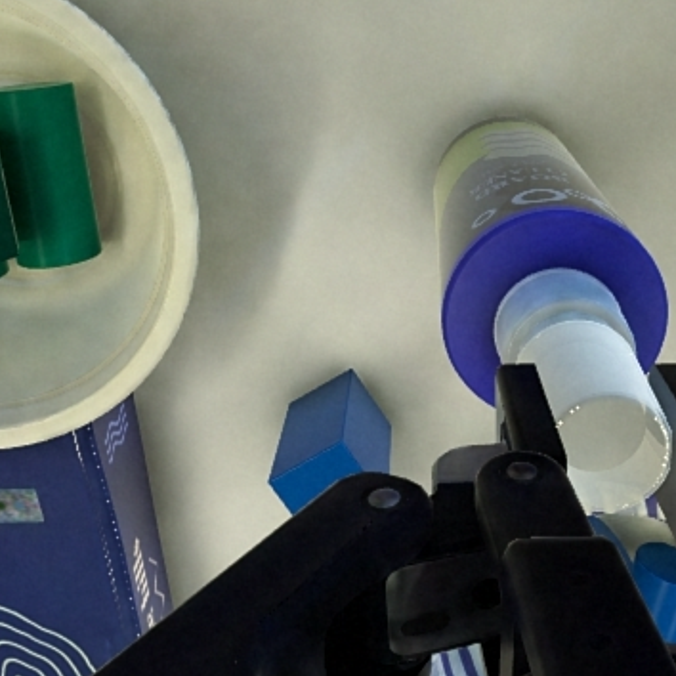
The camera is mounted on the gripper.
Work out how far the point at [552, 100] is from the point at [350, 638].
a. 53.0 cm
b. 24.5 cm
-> b.
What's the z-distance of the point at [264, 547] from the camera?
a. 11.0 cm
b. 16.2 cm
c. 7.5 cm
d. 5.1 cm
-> a.
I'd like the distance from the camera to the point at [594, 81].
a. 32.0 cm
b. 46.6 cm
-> a.
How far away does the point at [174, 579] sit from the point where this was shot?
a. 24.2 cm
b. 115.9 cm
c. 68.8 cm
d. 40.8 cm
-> d.
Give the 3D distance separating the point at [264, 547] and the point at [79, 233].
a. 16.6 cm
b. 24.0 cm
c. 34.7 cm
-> b.
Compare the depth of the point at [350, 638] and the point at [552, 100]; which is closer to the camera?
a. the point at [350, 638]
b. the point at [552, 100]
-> a.
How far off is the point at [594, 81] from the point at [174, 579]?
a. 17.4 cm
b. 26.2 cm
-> b.
